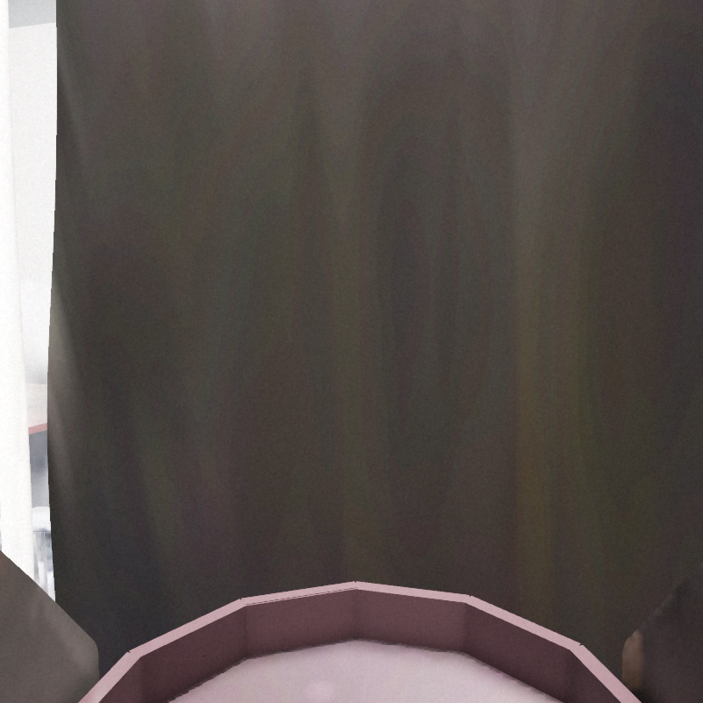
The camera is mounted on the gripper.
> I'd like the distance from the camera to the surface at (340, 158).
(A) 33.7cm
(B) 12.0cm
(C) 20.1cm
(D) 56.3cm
D
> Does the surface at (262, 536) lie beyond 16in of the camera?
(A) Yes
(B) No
A
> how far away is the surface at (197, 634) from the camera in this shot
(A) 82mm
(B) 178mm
A
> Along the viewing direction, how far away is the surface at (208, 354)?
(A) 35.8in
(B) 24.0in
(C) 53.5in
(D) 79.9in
B
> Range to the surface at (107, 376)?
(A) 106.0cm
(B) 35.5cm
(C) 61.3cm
C
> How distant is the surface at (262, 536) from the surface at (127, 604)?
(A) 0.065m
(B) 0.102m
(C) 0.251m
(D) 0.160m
D
